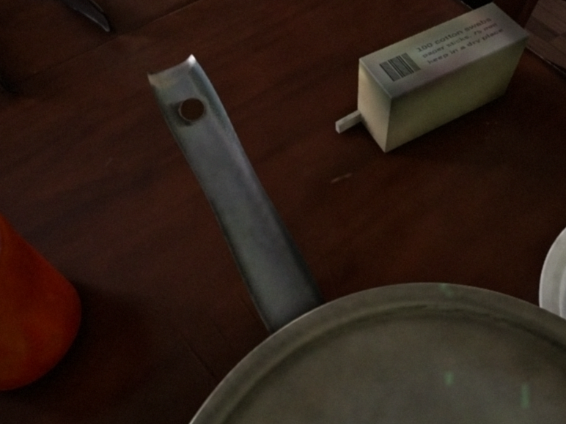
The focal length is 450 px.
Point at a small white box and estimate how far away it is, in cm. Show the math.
Location: (448, 55)
Endpoints: (335, 123), (525, 31)
Span in pixels = sqrt((525 - 335)**2 + (123 - 31)**2) = 211 px
Physical span ~ 13.3 cm
Distance = focal length * physical span / span in pixels = 450 * 13.3 / 211 = 28.4 cm
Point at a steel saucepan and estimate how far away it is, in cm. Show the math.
Location: (252, 249)
Endpoints: (208, 203), (258, 178)
Span in pixels = sqrt((258 - 208)**2 + (203 - 178)**2) = 56 px
Physical span ~ 2.3 cm
Distance = focal length * physical span / span in pixels = 450 * 2.3 / 56 = 18.5 cm
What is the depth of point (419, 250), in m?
0.27
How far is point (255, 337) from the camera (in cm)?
24.5
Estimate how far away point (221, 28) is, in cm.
37.3
